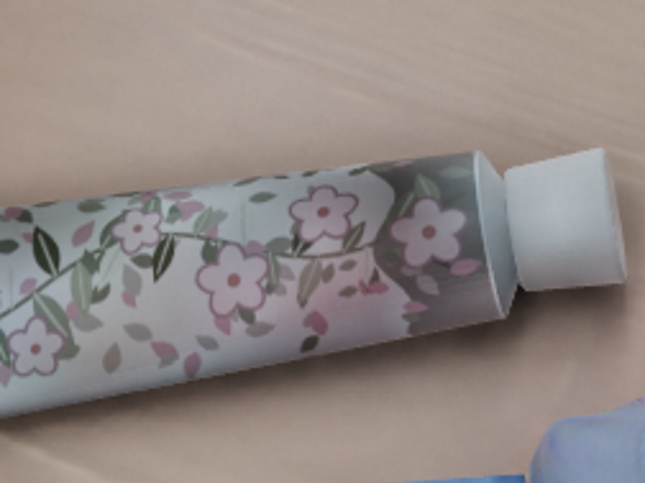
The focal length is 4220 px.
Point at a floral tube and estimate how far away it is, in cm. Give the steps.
Position in the image: (213, 254)
Edge pixels: (232, 179), (262, 365)
Size in the image = sqrt((262 - 232)^2 + (365 - 179)^2) = 188 px
True size: about 3.9 cm
Depth = focal length * true size / size in the image = 4220 * 3.9 / 188 = 87.5 cm
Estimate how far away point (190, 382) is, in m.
0.876
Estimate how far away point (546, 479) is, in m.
0.803
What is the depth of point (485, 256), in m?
0.850
